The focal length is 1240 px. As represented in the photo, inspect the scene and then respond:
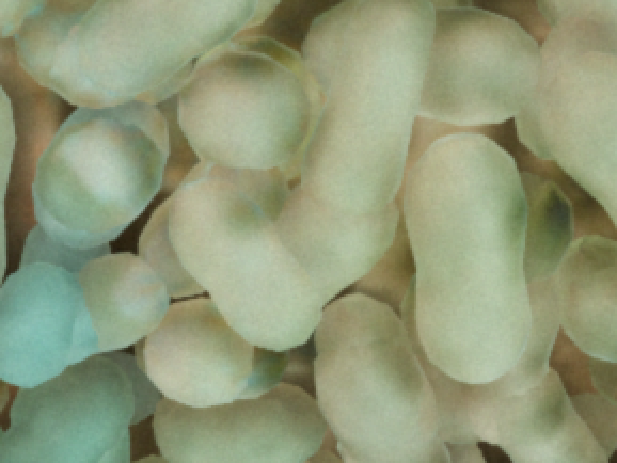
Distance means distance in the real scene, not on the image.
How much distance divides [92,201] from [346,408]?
0.041 m

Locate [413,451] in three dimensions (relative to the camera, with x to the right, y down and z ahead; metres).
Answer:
(0.013, 0.028, 0.160)

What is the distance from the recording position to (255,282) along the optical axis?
143 millimetres

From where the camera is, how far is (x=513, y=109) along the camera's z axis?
0.147 m

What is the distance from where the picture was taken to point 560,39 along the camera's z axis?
5.81 inches

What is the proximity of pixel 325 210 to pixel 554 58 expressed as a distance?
32mm

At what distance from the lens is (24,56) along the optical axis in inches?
5.67

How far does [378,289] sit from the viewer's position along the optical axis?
0.163m

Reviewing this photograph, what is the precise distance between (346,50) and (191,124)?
0.065ft

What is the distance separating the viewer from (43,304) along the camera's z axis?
5.69 inches

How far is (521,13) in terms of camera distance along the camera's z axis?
155mm

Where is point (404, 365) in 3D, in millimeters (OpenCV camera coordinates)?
(12, 17, 154)

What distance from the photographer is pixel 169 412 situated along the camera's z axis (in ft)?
0.538

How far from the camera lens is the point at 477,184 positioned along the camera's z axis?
0.137m

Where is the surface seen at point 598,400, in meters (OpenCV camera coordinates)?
(0.040, 0.024, 0.176)
